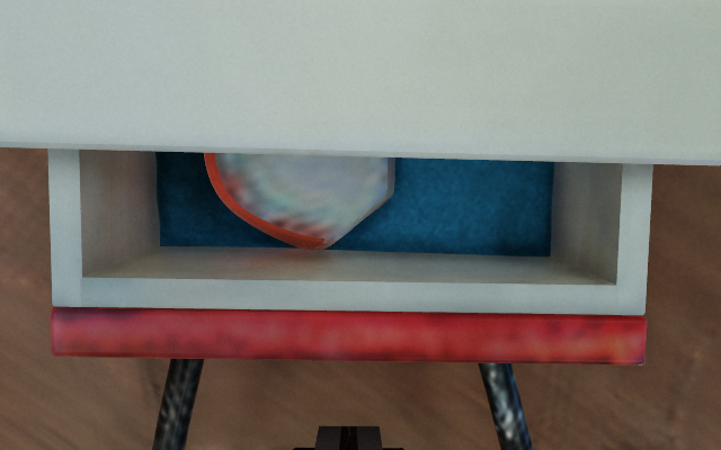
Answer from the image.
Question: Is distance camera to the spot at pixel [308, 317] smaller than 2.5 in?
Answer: Nope

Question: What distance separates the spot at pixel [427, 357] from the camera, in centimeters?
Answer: 12.7 cm

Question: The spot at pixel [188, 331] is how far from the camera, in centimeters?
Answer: 12.6 cm

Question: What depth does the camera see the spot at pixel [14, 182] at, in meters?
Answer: 0.209 m

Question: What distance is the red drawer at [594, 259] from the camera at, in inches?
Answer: 5.4 in

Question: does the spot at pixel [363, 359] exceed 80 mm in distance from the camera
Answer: Yep

